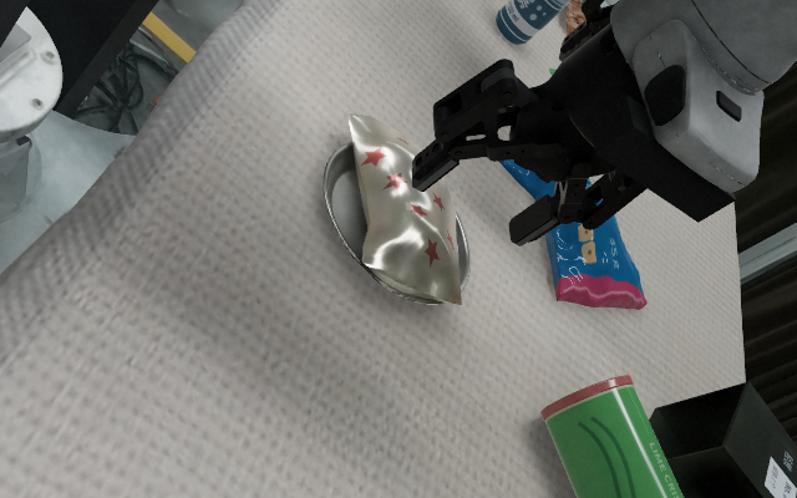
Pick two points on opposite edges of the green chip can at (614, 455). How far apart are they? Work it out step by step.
Physical size ≈ 6.9 cm
Endpoints: (567, 476), (656, 438)
Size in pixels = √((656 − 567)² + (476 − 438)²) = 97 px
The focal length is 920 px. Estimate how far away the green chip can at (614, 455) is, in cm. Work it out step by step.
Depth = focal length × physical size / size in pixels = 920 × 6.9 / 97 = 65.4 cm
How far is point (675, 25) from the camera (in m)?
0.479
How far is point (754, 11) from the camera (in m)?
0.464
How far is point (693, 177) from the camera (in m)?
0.495
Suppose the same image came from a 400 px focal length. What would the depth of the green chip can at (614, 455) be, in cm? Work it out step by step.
Depth = focal length × physical size / size in pixels = 400 × 6.9 / 97 = 28.5 cm
